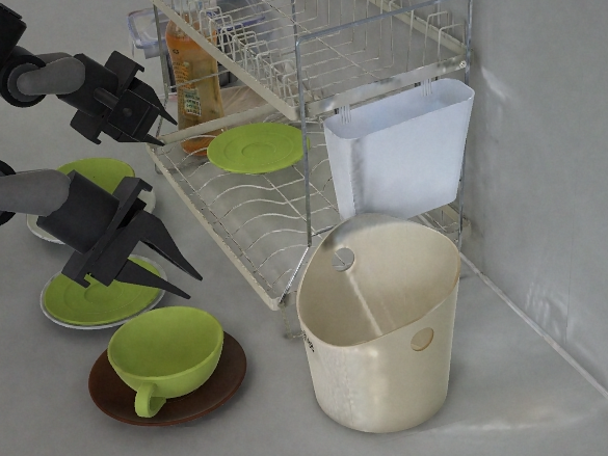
Check whether the distance from the camera to the cream bucket at column 374, row 328 exceeds 2700 mm. (Y/N) N
What distance separates the white cutlery holder at column 401, row 180 from the camera? 1056 mm
does the green saucer at column 275, row 153 sit further than 3100 mm away from the lens
(Y/N) N
Distance of the point at column 130, row 334 from the lens? 1092 mm
